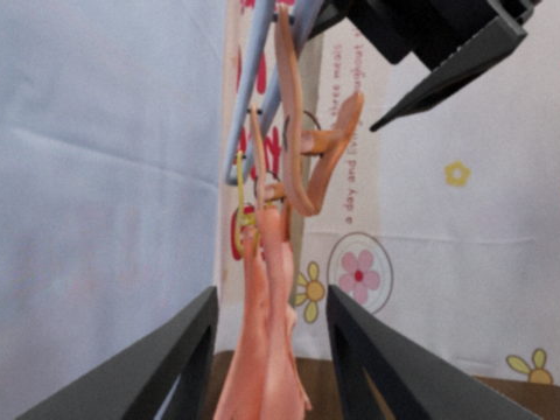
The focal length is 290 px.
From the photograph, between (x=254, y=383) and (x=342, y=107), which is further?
(x=254, y=383)

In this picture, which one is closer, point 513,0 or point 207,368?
point 207,368

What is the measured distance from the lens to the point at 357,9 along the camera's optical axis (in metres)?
0.20

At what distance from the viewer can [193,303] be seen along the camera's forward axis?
91mm

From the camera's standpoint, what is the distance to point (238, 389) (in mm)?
172

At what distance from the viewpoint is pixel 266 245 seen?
0.382ft

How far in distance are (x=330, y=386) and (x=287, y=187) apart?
0.47 meters

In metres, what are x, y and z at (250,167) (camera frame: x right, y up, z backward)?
(-0.020, 0.029, -0.194)

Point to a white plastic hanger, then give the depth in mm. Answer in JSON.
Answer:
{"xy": [295, 144], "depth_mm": 98}

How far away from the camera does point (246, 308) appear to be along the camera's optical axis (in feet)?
0.56

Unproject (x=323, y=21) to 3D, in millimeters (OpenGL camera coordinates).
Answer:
(27, 117, -180)

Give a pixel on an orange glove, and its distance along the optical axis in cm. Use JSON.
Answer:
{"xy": [281, 280], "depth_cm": 12.4}

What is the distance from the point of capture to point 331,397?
0.44m

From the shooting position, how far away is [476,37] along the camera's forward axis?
153 millimetres

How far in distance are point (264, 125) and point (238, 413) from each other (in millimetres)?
174

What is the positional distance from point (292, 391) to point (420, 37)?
23.5 centimetres

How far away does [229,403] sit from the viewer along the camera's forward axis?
0.17 metres

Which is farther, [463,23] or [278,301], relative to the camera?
[463,23]

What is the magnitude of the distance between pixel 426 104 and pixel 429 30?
53 mm
